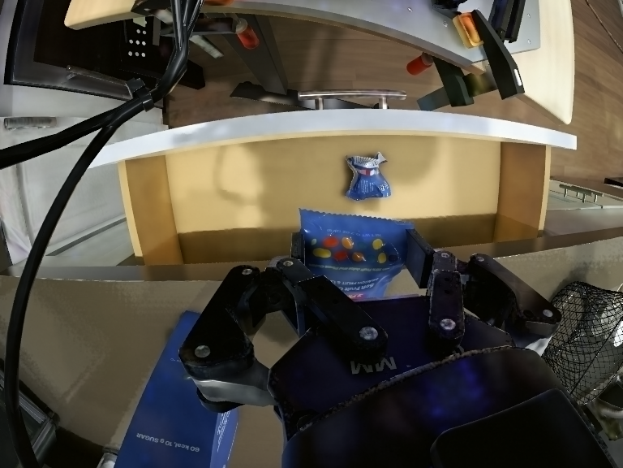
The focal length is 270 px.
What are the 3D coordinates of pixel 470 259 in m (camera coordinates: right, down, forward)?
(0.079, 0.013, 0.118)

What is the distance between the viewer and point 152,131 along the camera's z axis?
793 mm

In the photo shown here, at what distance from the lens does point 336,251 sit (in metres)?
0.15

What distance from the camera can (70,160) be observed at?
42.8cm

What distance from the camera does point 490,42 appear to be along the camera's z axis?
17.5 centimetres

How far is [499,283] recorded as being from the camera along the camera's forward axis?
0.10m

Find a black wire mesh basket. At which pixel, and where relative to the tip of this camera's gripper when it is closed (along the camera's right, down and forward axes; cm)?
[585,294], offset (37.3, 8.4, 7.1)

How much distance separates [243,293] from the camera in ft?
0.33

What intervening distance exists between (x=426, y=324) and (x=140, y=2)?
31.6 centimetres

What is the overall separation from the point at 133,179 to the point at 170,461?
0.963 ft

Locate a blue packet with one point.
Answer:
[363,189]

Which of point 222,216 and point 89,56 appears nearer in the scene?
point 222,216

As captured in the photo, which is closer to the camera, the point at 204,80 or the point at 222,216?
the point at 222,216

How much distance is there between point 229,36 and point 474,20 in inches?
15.39

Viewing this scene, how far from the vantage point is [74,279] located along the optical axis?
22.1cm

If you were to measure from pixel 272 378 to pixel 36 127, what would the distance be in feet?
2.08

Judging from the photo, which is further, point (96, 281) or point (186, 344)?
point (96, 281)

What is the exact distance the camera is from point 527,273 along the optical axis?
22.7cm

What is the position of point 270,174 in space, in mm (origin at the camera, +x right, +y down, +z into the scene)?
(-57, -83, 367)
